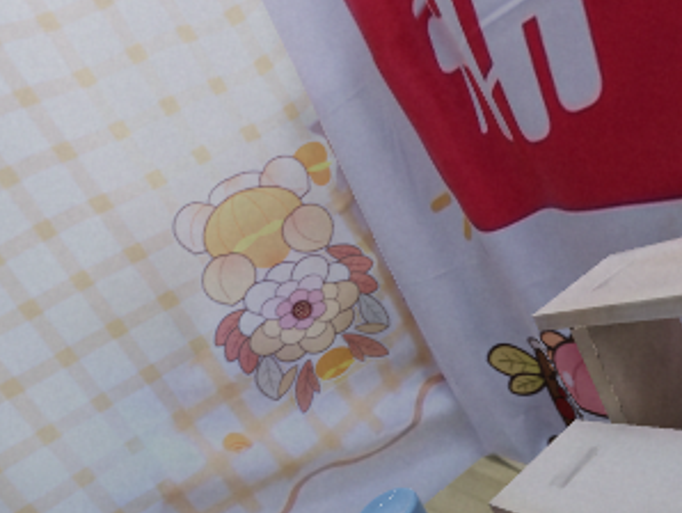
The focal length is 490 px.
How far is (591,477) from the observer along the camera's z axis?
178 mm

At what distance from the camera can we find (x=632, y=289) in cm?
19.4

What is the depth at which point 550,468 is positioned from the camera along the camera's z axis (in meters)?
0.198

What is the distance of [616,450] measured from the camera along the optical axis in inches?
7.37

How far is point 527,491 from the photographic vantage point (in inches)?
7.48

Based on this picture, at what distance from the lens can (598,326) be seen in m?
0.207

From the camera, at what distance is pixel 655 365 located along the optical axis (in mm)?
218
